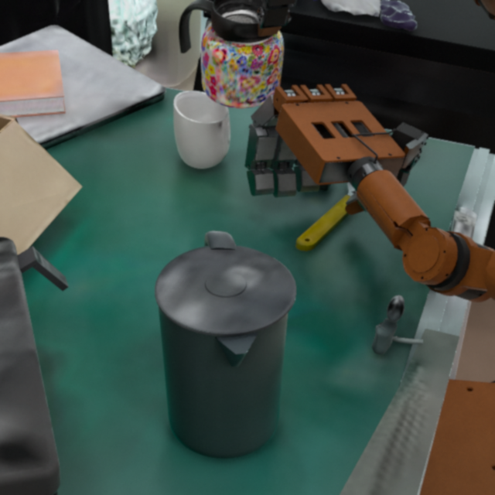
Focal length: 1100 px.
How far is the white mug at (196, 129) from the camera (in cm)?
159.1
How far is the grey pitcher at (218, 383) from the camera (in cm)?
112.8
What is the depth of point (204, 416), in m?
1.104
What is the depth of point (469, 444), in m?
1.756
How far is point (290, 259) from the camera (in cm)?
143.4
